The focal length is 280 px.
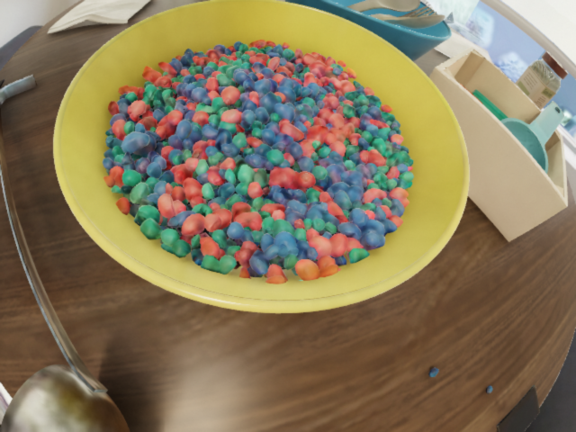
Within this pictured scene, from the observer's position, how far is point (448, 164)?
0.109 metres

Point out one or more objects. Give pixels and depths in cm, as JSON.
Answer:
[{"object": "metal ladle", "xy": [78, 401], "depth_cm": 5.6}, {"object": "yellow bowl", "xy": [81, 180], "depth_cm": 7.4}]

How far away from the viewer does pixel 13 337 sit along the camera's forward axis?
3.45 inches

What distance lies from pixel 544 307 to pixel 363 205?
0.204m

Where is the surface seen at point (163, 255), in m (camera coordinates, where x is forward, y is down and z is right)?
(0.080, 0.012, -0.038)

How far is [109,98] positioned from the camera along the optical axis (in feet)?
0.343

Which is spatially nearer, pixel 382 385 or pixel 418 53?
pixel 382 385

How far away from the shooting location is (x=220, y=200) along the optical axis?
0.107 meters

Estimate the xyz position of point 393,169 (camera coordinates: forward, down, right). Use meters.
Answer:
(0.127, -0.022, 0.050)

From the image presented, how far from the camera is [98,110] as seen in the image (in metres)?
0.098

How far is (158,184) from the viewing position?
0.096m

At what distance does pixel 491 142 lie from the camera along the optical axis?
0.487 feet

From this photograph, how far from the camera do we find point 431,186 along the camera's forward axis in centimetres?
11.1

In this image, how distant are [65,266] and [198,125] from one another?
0.101 metres

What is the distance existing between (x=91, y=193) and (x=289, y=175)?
7.7 centimetres

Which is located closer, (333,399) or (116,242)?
(116,242)

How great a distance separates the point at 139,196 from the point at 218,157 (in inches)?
1.43

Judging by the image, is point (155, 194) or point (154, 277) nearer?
point (154, 277)
